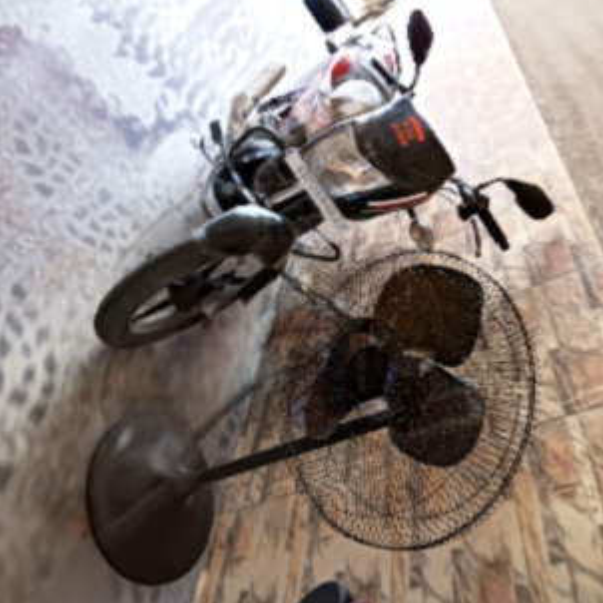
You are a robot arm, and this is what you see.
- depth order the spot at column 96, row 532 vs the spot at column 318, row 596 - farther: The spot at column 96, row 532.
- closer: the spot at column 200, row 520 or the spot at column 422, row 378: The spot at column 422, row 378.
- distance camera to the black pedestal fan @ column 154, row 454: 5.4 feet.
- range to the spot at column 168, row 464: 5.4 feet.
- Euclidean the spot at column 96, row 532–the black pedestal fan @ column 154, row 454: 0.8 feet.
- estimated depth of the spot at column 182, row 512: 5.4 feet.
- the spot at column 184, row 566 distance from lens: 5.4 feet.
